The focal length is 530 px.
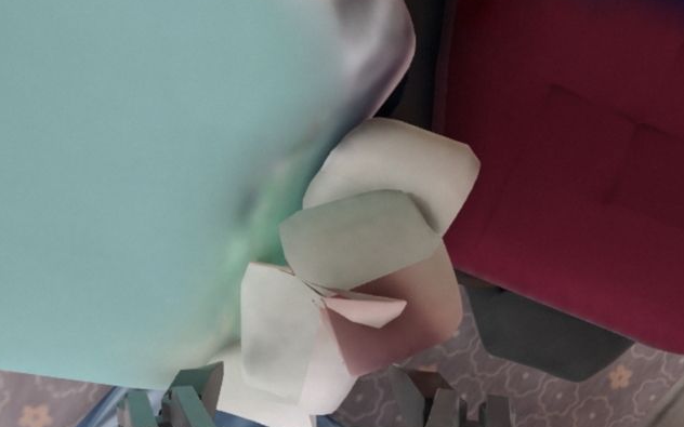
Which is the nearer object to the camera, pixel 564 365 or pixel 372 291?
pixel 372 291

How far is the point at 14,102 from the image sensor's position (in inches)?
7.62

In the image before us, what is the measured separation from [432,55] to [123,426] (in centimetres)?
36.5

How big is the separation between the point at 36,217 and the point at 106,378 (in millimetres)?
87

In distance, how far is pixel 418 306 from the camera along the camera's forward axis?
0.683ft

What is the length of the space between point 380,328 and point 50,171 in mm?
146

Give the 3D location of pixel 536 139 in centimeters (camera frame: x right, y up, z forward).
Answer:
(12.7, 4.8, 38.3)

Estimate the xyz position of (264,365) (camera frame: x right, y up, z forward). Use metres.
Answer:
(-0.032, -0.063, 0.211)

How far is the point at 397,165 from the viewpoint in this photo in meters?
0.24

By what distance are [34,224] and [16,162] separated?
0.085 feet

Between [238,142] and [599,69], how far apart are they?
0.906ft

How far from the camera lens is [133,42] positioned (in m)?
0.20

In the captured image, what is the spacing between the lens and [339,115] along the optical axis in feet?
0.81

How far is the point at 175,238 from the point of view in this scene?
0.23 metres

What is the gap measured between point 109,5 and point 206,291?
124 millimetres

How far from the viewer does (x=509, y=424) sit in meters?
0.13

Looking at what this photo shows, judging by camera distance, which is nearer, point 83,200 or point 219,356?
point 83,200

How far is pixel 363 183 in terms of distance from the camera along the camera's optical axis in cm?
24.6

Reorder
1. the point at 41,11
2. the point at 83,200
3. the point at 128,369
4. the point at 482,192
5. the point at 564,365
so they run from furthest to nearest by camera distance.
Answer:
1. the point at 564,365
2. the point at 482,192
3. the point at 128,369
4. the point at 83,200
5. the point at 41,11

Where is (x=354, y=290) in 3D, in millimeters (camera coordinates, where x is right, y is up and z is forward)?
(4, -28, 194)

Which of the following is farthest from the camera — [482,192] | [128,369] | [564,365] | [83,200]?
[564,365]

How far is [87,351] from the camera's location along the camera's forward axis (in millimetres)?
227
